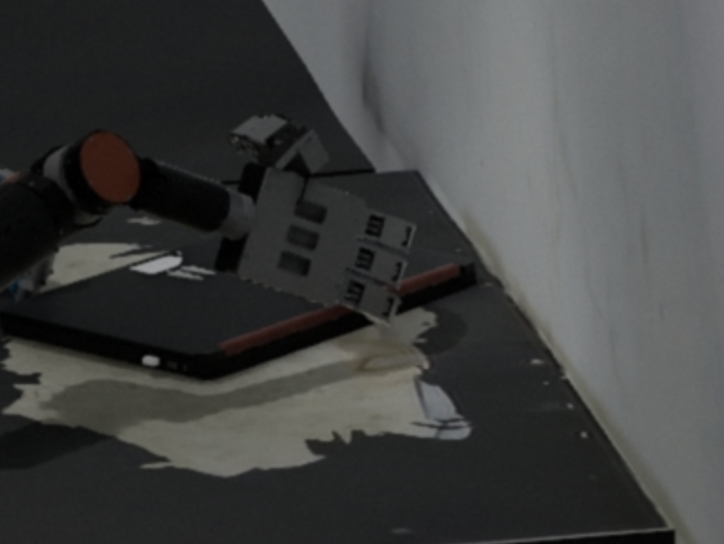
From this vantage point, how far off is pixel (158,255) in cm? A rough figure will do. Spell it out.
Four hundred fifty-nine centimetres
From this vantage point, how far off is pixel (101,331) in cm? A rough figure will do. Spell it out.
Four hundred thirty-four centimetres
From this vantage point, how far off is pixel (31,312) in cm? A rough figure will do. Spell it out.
Four hundred forty-one centimetres
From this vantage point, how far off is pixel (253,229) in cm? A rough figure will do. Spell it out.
Four hundred twenty-one centimetres
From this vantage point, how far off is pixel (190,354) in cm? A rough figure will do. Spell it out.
Four hundred twenty-seven centimetres
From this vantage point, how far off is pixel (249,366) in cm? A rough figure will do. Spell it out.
Four hundred thirty-one centimetres
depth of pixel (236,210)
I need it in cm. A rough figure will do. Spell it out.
Four hundred nineteen centimetres
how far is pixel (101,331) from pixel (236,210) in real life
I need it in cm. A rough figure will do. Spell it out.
Twenty-two centimetres
